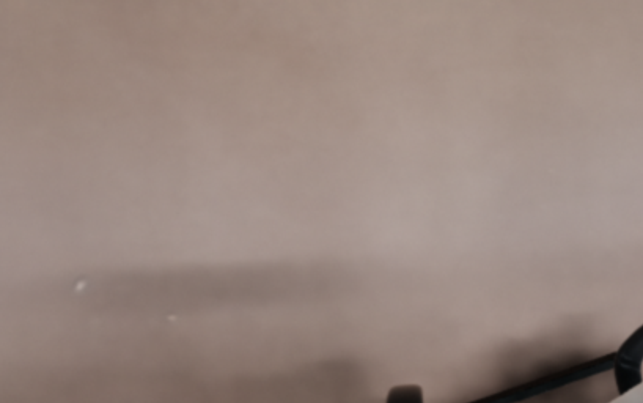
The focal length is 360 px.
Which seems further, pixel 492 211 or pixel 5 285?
pixel 5 285

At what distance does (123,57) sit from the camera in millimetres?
308

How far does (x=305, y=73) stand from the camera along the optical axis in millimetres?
282

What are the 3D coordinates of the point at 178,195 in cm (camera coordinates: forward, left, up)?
(29.0, 9.1, -0.1)

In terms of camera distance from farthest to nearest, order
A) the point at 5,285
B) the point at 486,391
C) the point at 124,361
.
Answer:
the point at 5,285 > the point at 124,361 > the point at 486,391

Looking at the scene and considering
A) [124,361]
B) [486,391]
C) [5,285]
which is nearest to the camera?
[486,391]

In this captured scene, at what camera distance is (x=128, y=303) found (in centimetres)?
28.9

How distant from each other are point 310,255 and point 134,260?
0.12 m

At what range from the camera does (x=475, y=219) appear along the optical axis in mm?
245

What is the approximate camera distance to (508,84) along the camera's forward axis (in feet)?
0.82

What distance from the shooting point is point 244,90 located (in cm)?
28.9

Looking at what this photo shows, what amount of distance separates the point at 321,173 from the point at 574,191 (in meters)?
0.19

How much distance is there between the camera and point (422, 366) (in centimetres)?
24.0

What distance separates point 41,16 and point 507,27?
321mm

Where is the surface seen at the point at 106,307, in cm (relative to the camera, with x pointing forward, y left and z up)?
(29.2, 14.2, -7.9)

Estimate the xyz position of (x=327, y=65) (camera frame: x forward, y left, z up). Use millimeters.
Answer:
(279, -13, 93)

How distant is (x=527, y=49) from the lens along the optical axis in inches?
9.90

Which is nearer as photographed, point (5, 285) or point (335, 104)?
point (335, 104)

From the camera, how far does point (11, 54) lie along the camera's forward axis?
32.3 cm

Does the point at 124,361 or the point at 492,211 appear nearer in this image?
the point at 492,211

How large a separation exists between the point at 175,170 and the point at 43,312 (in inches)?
5.33

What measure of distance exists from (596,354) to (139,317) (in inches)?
13.26

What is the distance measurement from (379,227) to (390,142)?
0.203 ft
